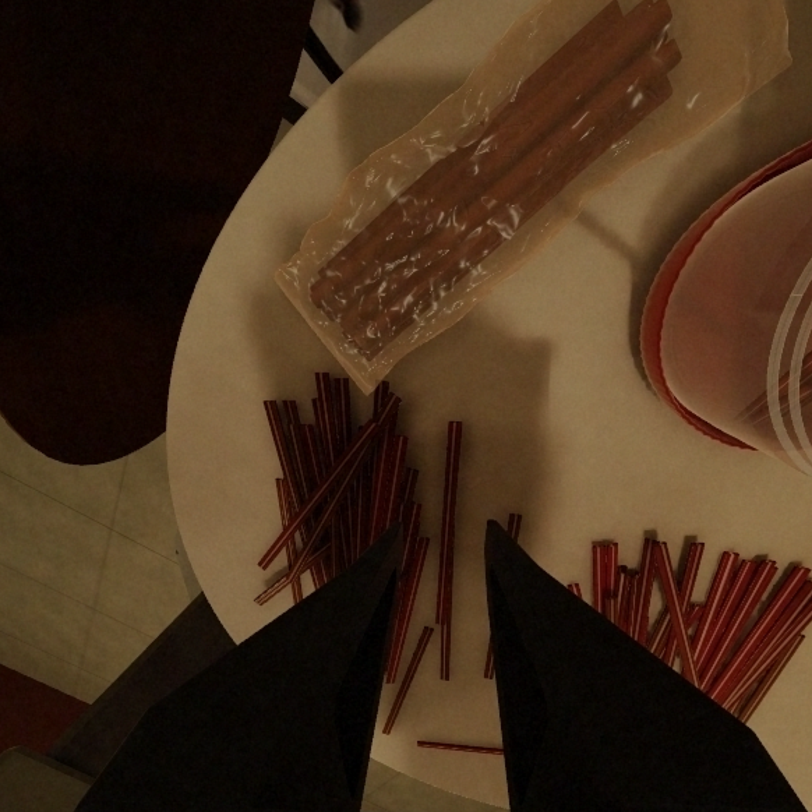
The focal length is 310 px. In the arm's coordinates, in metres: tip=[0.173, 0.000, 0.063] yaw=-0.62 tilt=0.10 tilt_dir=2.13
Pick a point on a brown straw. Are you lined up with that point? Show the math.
Brown straw: at (394, 709)
Where the gripper would land: (452, 480)
Error right in the image ≈ -0.035 m
Error up in the image ≈ -0.194 m
Image right, in the arm's axes = (cos(yaw), sin(yaw)) = (cos(-0.62), sin(-0.62)) = (0.814, -0.581)
Image up, in the arm's axes = (-sin(yaw), cos(yaw)) = (0.581, 0.814)
Move = error right × image right + error up × image up = -0.035 × (0.814, -0.581) + (-0.194) × (0.581, 0.814) = (-0.141, -0.138) m
New position = tip + move = (0.173, 0.000) + (-0.141, -0.138) = (0.032, -0.138) m
Distance to move = √((-0.141)² + (-0.138)²) = 0.197 m
Lined up (within 0.02 m)? 0.197 ≥ 0.02, so no
